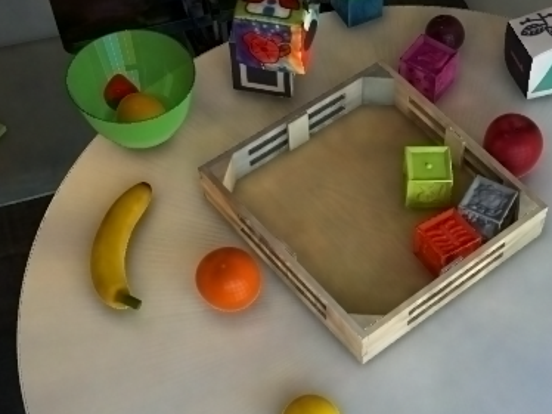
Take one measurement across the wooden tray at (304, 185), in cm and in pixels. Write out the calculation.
Physical size ~ 30.6 cm
Edges: (291, 112), (461, 292)
Size in the image = sqrt((461 - 291)**2 + (292 - 112)**2) = 248 px
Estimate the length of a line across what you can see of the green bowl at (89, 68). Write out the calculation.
Physical size ~ 15.2 cm
Edges: (92, 127), (177, 41)
Size in the image = sqrt((177 - 92)**2 + (127 - 41)**2) = 121 px
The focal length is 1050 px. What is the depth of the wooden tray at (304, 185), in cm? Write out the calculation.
Distance from the camera = focal length * physical size / size in the image = 1050 * 30.6 / 248 = 129.6 cm
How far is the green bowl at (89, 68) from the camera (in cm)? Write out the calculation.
Distance from the camera = focal length * physical size / size in the image = 1050 * 15.2 / 121 = 131.9 cm
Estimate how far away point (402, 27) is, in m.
1.442
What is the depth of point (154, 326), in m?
1.168
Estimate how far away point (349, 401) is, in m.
1.132
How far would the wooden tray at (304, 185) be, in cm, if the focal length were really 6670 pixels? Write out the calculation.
Distance from the camera = focal length * physical size / size in the image = 6670 * 30.6 / 248 = 823.0 cm
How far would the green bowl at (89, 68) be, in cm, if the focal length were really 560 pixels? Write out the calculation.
Distance from the camera = focal length * physical size / size in the image = 560 * 15.2 / 121 = 70.3 cm
